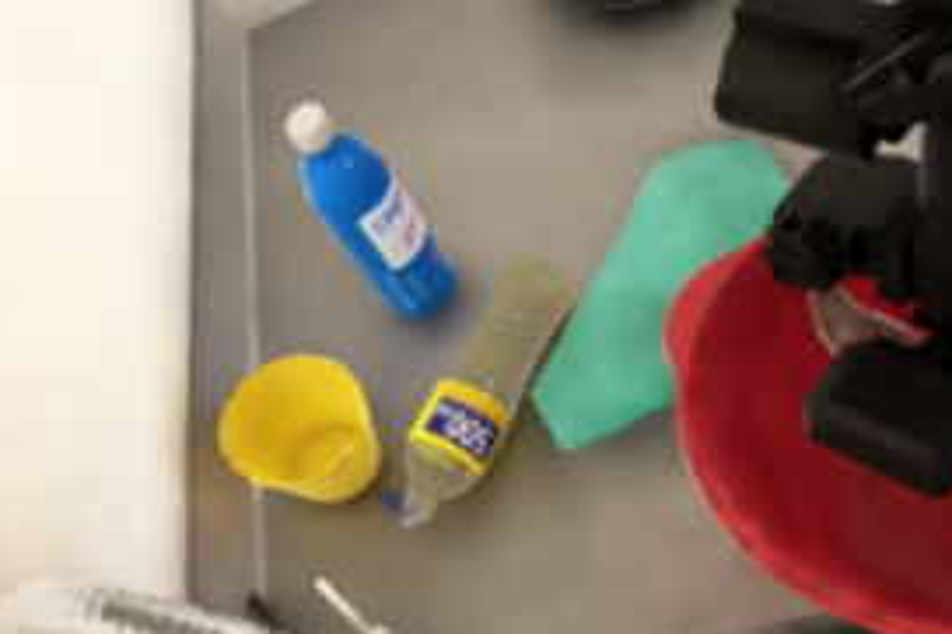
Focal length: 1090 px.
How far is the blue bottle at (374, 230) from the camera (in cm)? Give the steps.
Physical size ~ 5.9 cm
Edges: (346, 249), (412, 205)
Apparent size = sqrt((412 - 346)**2 + (249 - 205)**2) = 79 px
Distance = focal length * physical size / apparent size = 1090 * 5.9 / 79 = 81.4 cm
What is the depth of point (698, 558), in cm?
69.0
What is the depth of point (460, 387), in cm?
76.9
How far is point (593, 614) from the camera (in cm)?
70.1
